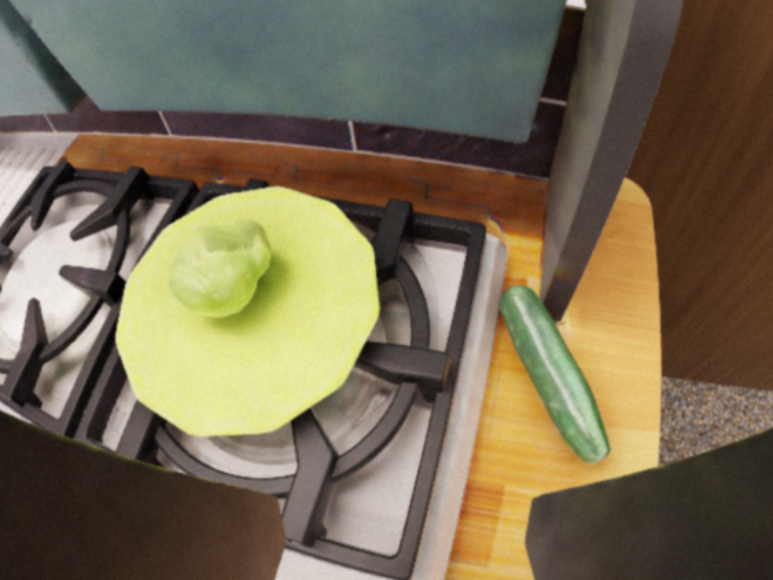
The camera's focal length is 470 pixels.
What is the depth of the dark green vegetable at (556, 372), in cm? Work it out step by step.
True size: about 1.8 cm
Opposite edges: (533, 384), (577, 362)
Apparent size = sqrt((577 - 533)^2 + (384 - 362)^2) = 49 px
Distance = focal length * true size / apparent size = 470 * 1.8 / 49 = 17.3 cm
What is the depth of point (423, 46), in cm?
14.3
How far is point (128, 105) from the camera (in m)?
0.20
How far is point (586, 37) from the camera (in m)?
0.14
